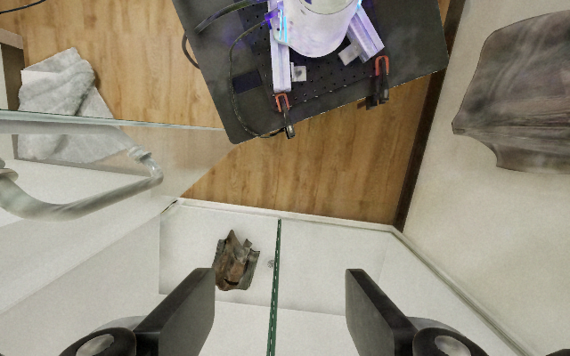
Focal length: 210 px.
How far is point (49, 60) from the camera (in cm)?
120.0
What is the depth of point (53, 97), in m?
1.195
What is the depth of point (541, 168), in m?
0.603
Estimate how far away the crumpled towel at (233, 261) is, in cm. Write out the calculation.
Real size ≈ 27.7 cm
Edge pixels: (214, 256), (255, 267)
Size in the image = sqrt((255 - 214)^2 + (267 - 256)^2) = 42 px
Depth = focal length * real size / size in the image = 210 * 27.7 / 42 = 138.5 cm
